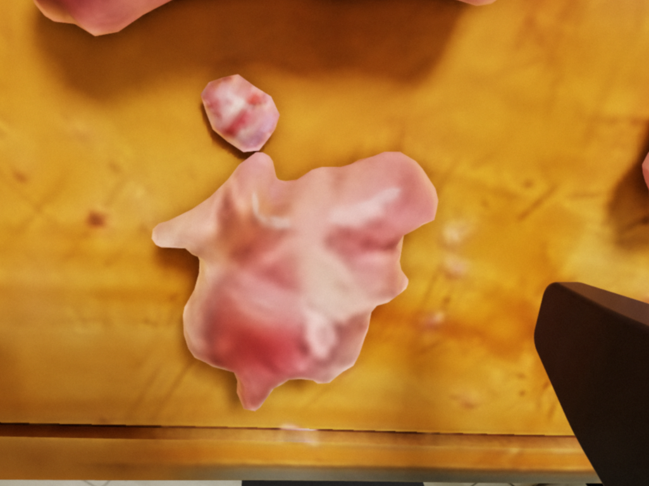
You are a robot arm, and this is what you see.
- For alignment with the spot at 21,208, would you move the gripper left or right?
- left
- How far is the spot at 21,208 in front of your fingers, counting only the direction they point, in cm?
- about 3.0 centimeters
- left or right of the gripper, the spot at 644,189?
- right
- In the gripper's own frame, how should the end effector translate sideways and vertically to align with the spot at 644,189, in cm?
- 7.5 centimeters right and 1.1 centimeters up
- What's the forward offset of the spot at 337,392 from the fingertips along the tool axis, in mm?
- about 30 millimeters
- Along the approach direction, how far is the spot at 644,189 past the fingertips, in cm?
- about 3.0 centimeters
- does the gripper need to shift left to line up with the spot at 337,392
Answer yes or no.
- no
